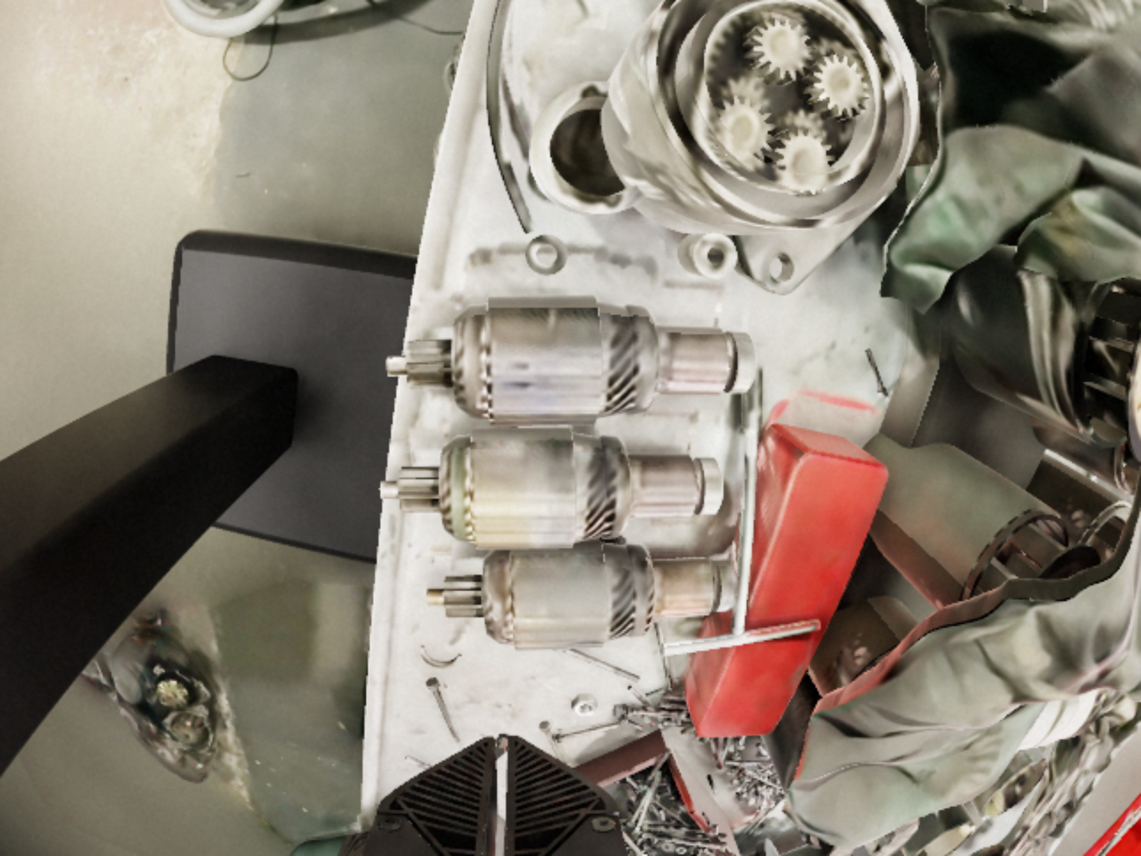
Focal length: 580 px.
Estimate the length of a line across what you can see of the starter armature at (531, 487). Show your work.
True span ≈ 16.2 cm
Edges: (380, 491), (723, 482)
Apparent span = √((723 − 380)² + (491 − 482)²) = 343 px
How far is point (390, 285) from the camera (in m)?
0.86
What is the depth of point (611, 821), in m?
0.11
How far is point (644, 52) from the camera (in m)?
0.12
